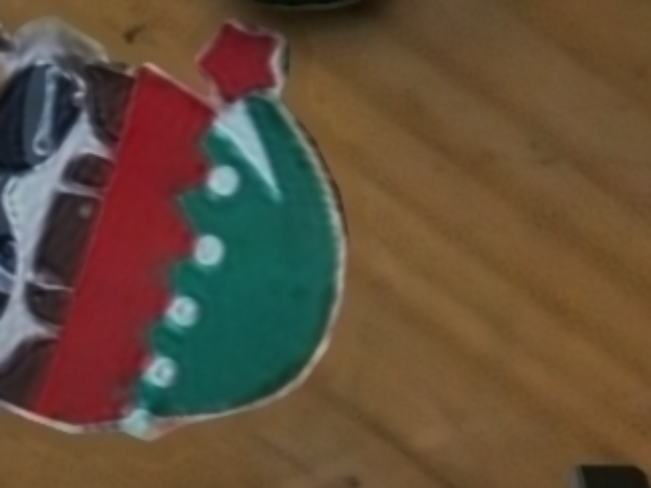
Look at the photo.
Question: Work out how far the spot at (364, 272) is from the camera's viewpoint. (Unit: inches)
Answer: Looks like 9.0 inches.

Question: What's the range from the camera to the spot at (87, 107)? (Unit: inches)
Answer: It's 9.1 inches away.

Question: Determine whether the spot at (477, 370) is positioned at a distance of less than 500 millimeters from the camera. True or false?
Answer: True

